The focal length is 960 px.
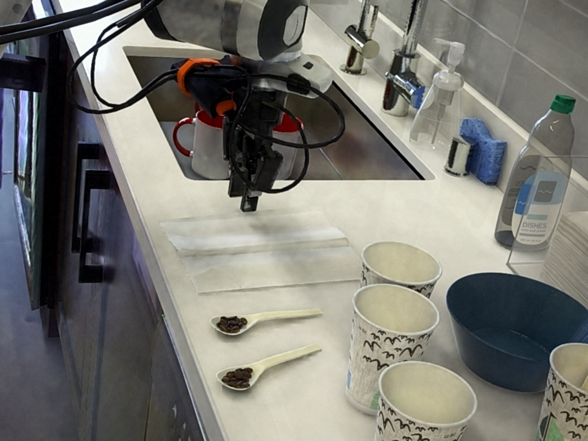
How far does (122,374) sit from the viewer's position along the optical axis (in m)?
1.552

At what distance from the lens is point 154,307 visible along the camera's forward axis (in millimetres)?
1315

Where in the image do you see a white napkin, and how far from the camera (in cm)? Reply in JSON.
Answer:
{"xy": [200, 242], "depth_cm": 123.0}

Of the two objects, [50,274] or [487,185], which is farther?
[50,274]

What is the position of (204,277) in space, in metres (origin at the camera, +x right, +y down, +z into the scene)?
(-0.108, 0.069, 1.162)

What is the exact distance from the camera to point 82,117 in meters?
1.919

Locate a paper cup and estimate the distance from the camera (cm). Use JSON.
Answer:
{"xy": [382, 335], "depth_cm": 92.7}

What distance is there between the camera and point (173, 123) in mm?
1973

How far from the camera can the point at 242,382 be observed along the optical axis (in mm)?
983

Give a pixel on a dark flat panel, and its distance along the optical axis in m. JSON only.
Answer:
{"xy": [33, 233], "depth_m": 2.274}

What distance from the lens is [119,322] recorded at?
1565 millimetres

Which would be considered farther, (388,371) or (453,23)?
(453,23)

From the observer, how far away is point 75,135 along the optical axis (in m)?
2.025

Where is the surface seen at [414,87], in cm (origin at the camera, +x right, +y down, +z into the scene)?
(20.7, -22.9, 166.0)

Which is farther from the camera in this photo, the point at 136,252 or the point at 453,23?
the point at 453,23

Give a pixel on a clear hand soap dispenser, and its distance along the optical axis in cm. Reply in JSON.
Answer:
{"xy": [434, 126], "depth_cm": 160.3}

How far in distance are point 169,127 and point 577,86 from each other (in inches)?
34.46

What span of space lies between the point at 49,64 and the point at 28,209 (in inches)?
17.78

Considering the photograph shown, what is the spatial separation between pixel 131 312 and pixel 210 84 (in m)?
0.452

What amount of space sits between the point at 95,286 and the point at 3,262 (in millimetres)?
1043

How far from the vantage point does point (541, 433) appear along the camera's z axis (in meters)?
0.945
